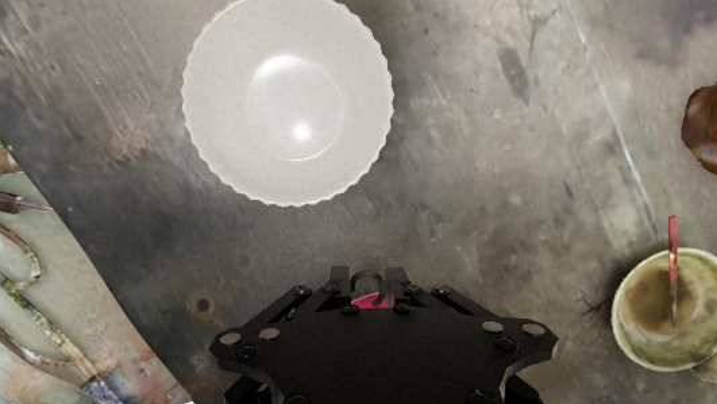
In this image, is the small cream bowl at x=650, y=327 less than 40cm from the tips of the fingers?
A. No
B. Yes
B. Yes
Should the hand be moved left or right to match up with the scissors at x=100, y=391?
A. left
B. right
A. left
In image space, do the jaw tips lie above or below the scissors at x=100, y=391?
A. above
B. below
A. above
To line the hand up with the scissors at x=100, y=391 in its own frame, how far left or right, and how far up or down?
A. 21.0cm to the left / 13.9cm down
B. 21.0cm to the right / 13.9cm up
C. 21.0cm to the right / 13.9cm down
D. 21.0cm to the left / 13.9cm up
A. 21.0cm to the left / 13.9cm down
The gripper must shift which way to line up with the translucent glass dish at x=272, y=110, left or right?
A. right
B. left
B. left
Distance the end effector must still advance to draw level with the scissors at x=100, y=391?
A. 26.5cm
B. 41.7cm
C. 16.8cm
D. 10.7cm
D. 10.7cm
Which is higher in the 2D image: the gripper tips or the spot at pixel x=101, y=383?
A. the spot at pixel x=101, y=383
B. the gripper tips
B. the gripper tips
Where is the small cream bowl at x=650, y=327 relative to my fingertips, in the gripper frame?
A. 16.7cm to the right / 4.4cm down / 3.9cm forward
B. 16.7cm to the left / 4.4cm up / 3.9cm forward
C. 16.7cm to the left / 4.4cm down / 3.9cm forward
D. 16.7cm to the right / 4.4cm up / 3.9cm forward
A. 16.7cm to the right / 4.4cm down / 3.9cm forward
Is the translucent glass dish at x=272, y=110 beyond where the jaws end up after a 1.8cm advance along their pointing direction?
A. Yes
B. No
A. Yes
